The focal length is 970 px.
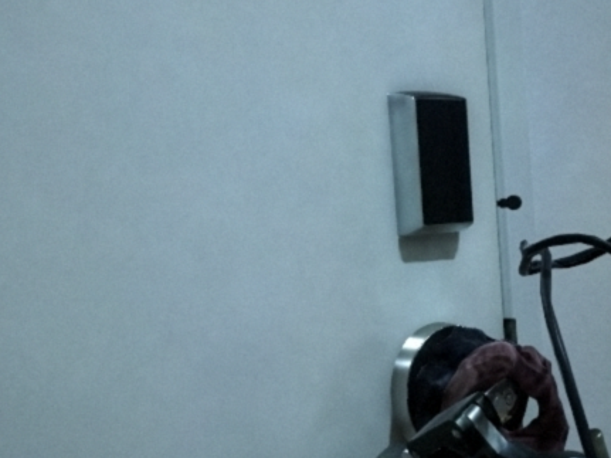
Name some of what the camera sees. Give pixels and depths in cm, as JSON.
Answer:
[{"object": "dark scrunchie", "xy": [435, 376], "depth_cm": 62.8}]

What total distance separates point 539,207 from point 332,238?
0.22 meters

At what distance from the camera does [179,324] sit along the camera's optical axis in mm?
560

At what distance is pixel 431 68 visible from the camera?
2.249ft

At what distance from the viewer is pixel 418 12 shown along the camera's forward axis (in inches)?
26.76

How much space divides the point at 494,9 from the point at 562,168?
144 mm

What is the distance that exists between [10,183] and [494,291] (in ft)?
1.21

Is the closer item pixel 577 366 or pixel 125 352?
pixel 125 352

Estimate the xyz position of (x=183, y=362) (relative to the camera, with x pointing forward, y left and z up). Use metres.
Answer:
(0.561, 0.071, -0.077)

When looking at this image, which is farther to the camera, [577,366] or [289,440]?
[577,366]

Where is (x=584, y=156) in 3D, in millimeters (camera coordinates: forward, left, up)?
(801, -230, 60)

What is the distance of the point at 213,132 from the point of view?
577 mm

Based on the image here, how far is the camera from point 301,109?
61.6 cm

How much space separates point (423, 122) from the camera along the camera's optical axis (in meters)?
0.65

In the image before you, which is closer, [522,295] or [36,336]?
[36,336]

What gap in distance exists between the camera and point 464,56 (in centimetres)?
70.6

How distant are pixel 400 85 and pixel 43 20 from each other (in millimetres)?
256

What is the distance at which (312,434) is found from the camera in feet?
2.02
